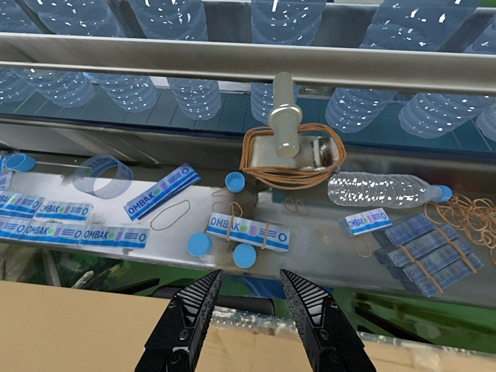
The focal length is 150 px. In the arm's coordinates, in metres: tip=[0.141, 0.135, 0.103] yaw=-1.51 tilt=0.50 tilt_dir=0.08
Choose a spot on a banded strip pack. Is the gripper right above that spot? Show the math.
Banded strip pack: at (239, 231)
Going straight down, the gripper lands at: (250, 265)
Gap right in the image ≈ -0.015 m
Gap up in the image ≈ 0.043 m
Image right, in the arm's axes = (cos(yaw), sin(yaw)) = (cos(-1.51), sin(-1.51)) = (0.061, -0.998)
Image up, in the arm's axes = (-sin(yaw), cos(yaw)) = (0.998, 0.061)
Move = gap right × image right + gap up × image up = -0.015 × (0.061, -0.998) + 0.043 × (0.998, 0.061) = (0.042, 0.018) m
Goal = tip + move = (0.141, 0.135) + (0.042, 0.018) = (0.183, 0.153) m
Length of the move = √(0.042² + 0.018²) = 0.046 m
Lined up (within 0.02 m)? 0.046 ≥ 0.02, so no
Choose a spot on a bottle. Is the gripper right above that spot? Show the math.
Bottle: at (383, 192)
Going straight down, the gripper lands at: (250, 265)
Gap right in the image ≈ 0.187 m
Gap up in the image ≈ 0.095 m
Image right, in the arm's axes = (cos(yaw), sin(yaw)) = (cos(-1.51), sin(-1.51)) = (0.061, -0.998)
Image up, in the arm's axes = (-sin(yaw), cos(yaw)) = (0.998, 0.061)
Move = gap right × image right + gap up × image up = 0.187 × (0.061, -0.998) + 0.095 × (0.998, 0.061) = (0.106, -0.181) m
Goal = tip + move = (0.141, 0.135) + (0.106, -0.181) = (0.247, -0.046) m
Length of the move = √(0.106² + (-0.181)²) = 0.210 m
Lined up (within 0.02 m)? 0.210 ≥ 0.02, so no
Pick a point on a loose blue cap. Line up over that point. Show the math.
Loose blue cap: at (241, 257)
Going straight down, the gripper lands at: (250, 265)
Gap right in the image ≈ -0.012 m
Gap up in the image ≈ 0.011 m
Image right, in the arm's axes = (cos(yaw), sin(yaw)) = (cos(-1.51), sin(-1.51)) = (0.061, -0.998)
Image up, in the arm's axes = (-sin(yaw), cos(yaw)) = (0.998, 0.061)
Move = gap right × image right + gap up × image up = -0.012 × (0.061, -0.998) + 0.011 × (0.998, 0.061) = (0.010, 0.013) m
Goal = tip + move = (0.141, 0.135) + (0.010, 0.013) = (0.151, 0.148) m
Length of the move = √(0.010² + 0.013²) = 0.016 m
Lined up before moving (within 0.02 m)? 0.016 < 0.02, so yes
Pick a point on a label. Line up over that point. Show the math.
Label: at (71, 210)
Going straight down, the gripper lands at: (250, 265)
Gap right in the image ≈ -0.307 m
Gap up in the image ≈ 0.083 m
Image right, in the arm's axes = (cos(yaw), sin(yaw)) = (cos(-1.51), sin(-1.51)) = (0.061, -0.998)
Image up, in the arm's axes = (-sin(yaw), cos(yaw)) = (0.998, 0.061)
Move = gap right × image right + gap up × image up = -0.307 × (0.061, -0.998) + 0.083 × (0.998, 0.061) = (0.064, 0.311) m
Goal = tip + move = (0.141, 0.135) + (0.064, 0.311) = (0.205, 0.446) m
Length of the move = √(0.064² + 0.311²) = 0.318 m
Lined up before moving (within 0.02 m)? 0.318 ≥ 0.02, so no
